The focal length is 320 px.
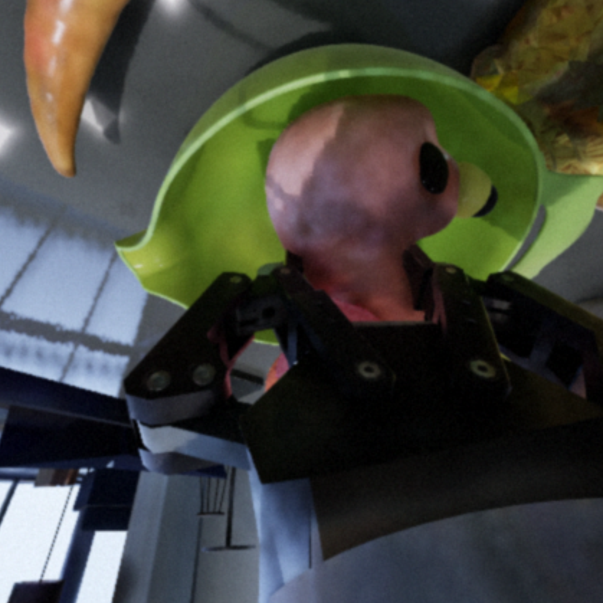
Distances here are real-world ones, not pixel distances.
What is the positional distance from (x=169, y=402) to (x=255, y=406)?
0.02 metres

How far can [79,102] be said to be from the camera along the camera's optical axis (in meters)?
0.13

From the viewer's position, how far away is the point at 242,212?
222 mm

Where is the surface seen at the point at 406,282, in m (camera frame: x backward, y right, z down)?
(-0.146, 0.046, -0.011)

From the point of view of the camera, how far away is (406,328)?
10.1 centimetres

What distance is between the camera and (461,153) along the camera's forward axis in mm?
175

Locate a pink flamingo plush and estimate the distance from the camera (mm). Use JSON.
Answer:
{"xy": [353, 192], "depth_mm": 111}

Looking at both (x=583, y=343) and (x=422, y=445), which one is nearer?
(x=422, y=445)

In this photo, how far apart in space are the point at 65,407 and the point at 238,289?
1782mm

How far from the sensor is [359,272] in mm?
135

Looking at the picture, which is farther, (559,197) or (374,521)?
(559,197)

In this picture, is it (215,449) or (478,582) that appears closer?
(478,582)

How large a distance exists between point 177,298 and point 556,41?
226mm

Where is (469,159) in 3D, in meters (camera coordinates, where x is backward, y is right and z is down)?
(-0.174, 0.094, -0.082)

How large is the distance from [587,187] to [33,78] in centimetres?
24.5

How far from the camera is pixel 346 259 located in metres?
0.13

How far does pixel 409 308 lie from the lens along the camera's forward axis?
0.476 feet

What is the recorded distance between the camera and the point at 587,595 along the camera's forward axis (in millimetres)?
31
